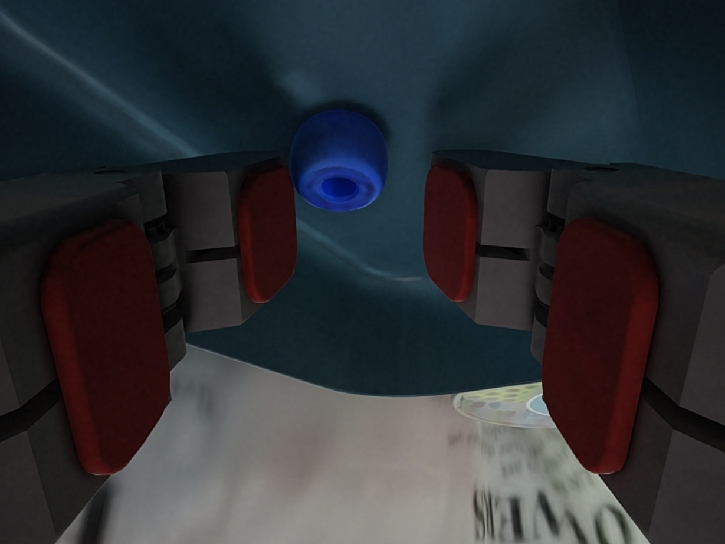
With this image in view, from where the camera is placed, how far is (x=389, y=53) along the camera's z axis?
0.12 metres

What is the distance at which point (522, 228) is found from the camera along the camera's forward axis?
0.322ft

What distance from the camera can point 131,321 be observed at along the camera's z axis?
65 mm

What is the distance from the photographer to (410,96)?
132 millimetres

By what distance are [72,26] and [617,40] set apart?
5.06 inches

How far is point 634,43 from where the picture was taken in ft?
0.37

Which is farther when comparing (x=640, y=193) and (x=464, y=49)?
(x=464, y=49)

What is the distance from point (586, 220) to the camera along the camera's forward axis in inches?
2.41

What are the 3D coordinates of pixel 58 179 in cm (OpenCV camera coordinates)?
(-4.9, -1.5, 7.9)

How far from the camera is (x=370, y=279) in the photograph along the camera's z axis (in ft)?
0.75

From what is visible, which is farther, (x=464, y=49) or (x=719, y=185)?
(x=464, y=49)

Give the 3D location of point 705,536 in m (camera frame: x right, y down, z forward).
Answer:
(0.034, 0.026, 0.048)

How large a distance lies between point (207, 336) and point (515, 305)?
0.10m

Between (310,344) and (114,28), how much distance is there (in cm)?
12.8

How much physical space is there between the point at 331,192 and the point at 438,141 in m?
0.04

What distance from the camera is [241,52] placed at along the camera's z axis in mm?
119

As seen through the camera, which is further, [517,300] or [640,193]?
[517,300]
